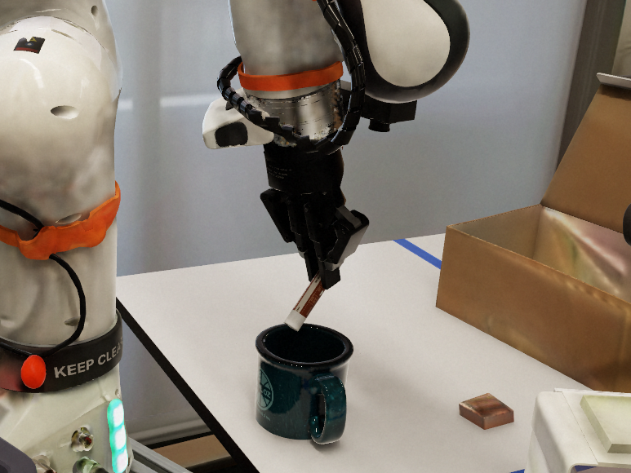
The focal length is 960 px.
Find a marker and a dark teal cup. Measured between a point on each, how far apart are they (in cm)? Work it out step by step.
Marker: pixel (306, 303), depth ≈ 99.7 cm
Dark teal cup: pixel (313, 396), depth ≈ 99.8 cm
Gap in the image plane ≈ 9.7 cm
Depth gap = 99.8 - 99.7 = 0.1 cm
Total distance = √(gap in the image plane² + depth gap²) = √(9.7² + 0.1²) = 9.7 cm
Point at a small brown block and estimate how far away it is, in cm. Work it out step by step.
Pixel: (489, 405)
Opposite edges: (464, 417), (506, 405)
Size in pixels = √((506 - 464)² + (417 - 405)²) = 44 px
Actual size ≈ 4.9 cm
Distance from the camera = focal length × actual size / size in pixels = 960 × 4.9 / 44 = 106.9 cm
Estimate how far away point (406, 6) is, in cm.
72.7
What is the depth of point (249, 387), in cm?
112.1
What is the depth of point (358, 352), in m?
1.214
